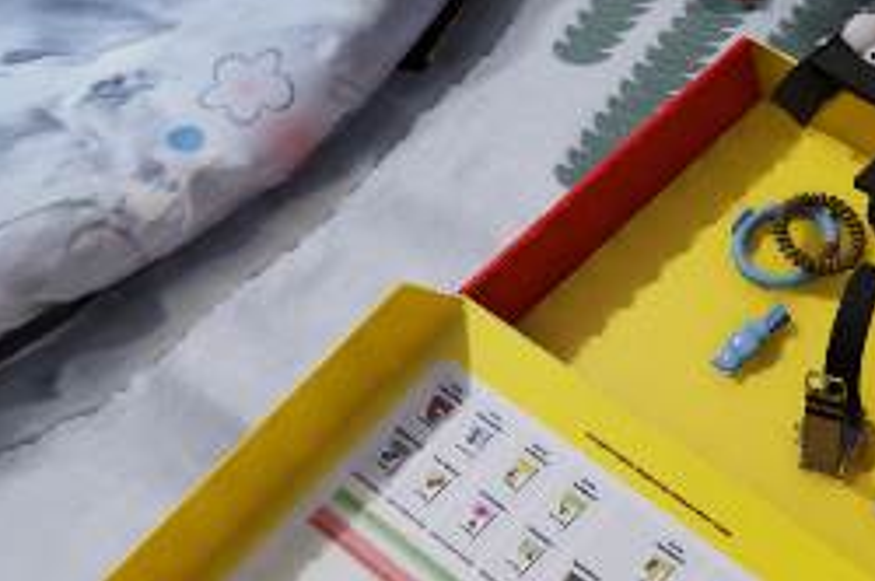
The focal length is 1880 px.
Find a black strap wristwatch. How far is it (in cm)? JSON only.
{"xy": [845, 425], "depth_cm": 106.0}
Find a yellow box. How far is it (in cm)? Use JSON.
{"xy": [505, 484], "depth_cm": 101.7}
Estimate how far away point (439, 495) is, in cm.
102.1
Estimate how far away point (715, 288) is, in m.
1.138
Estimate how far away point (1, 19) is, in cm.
124.9
